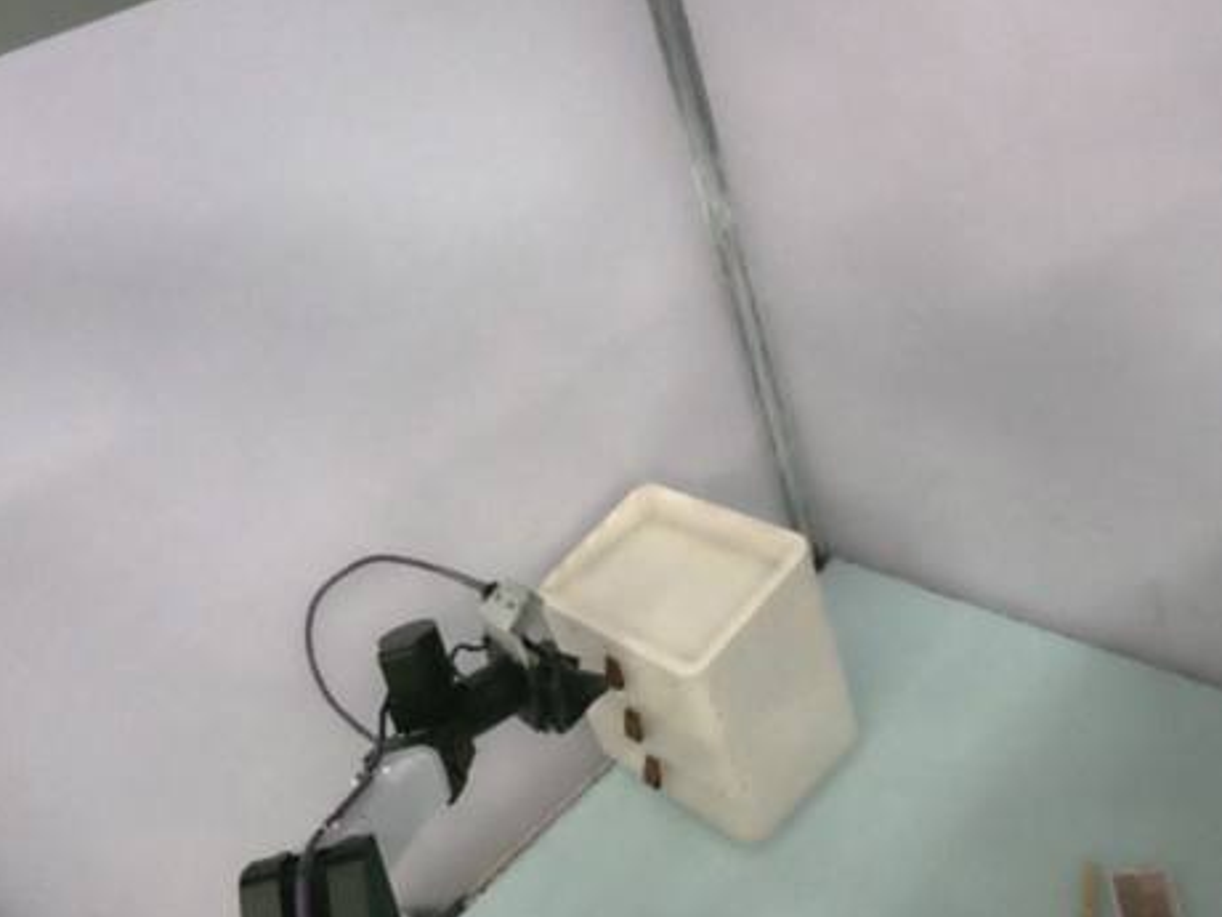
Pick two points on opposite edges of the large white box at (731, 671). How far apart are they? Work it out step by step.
True span ≈ 37.8 cm
Edge pixels: (591, 531), (829, 770)
Span in pixels = √((829 - 591)² + (770 - 531)²) = 337 px
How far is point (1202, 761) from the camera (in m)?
1.08
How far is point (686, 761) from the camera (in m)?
1.15
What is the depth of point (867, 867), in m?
1.09
